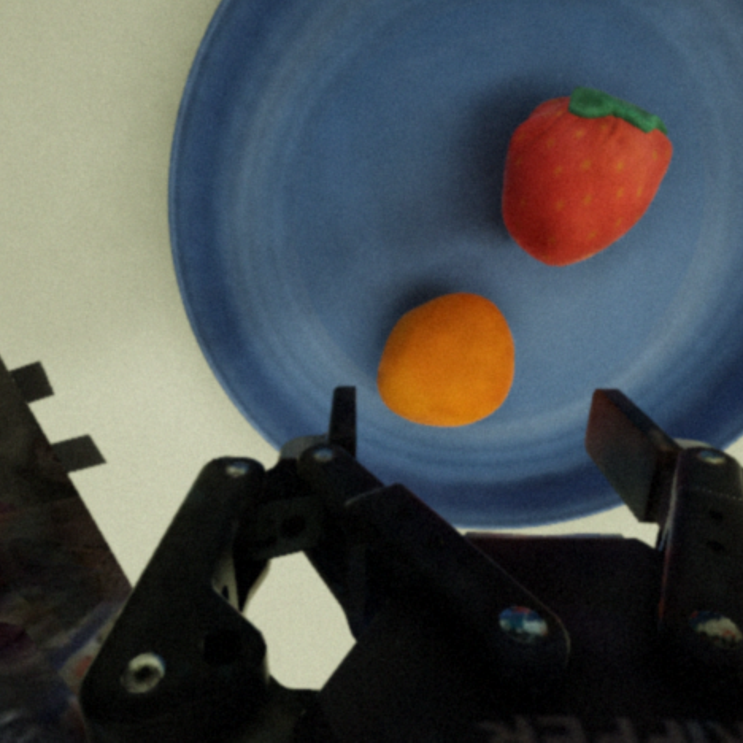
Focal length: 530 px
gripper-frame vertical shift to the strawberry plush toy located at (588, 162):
up by 2.8 inches
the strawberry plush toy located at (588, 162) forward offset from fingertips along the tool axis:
0.7 inches
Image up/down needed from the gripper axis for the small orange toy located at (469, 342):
up
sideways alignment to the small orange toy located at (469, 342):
right by 0.2 inches
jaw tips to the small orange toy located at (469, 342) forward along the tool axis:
1.1 inches
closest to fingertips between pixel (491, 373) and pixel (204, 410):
pixel (491, 373)
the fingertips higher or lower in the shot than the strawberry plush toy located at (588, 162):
lower
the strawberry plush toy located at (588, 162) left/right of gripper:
right
